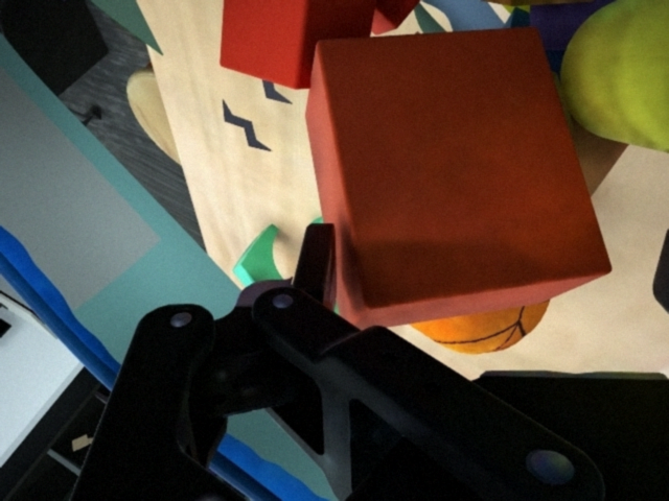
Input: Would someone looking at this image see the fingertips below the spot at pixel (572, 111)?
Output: Yes.
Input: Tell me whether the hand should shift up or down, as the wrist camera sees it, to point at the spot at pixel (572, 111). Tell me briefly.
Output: Up, as the camera sees it.
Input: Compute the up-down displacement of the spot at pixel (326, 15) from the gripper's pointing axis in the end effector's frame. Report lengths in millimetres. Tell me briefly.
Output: That's 56 mm up, gripper frame.
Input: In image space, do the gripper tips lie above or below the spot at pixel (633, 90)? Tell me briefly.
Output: In the 2D image, the gripper tips are below the spot at pixel (633, 90).
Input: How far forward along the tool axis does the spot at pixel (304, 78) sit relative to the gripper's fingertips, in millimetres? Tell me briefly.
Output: About 21 mm, forward only.
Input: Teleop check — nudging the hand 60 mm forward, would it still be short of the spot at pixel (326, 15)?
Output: no
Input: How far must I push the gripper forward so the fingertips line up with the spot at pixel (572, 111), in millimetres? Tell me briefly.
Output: Around 19 mm to go.
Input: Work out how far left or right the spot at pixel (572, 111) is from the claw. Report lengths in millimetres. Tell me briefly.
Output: Should be 25 mm to the right.
